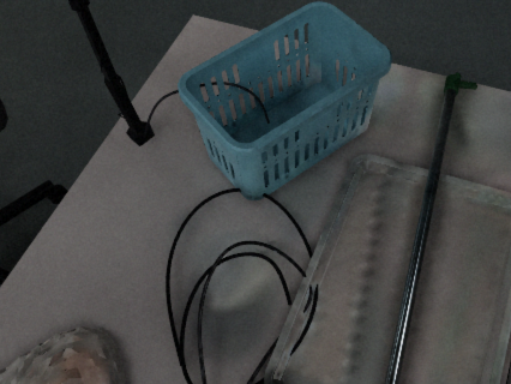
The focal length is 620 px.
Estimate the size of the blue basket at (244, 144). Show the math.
True size: about 29.9 cm
Edge pixels: (206, 147), (374, 36)
Size in the image = sqrt((374 - 206)^2 + (147 - 36)^2) = 201 px
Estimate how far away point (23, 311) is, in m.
0.879
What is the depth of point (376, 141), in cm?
100.8
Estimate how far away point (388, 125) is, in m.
1.024
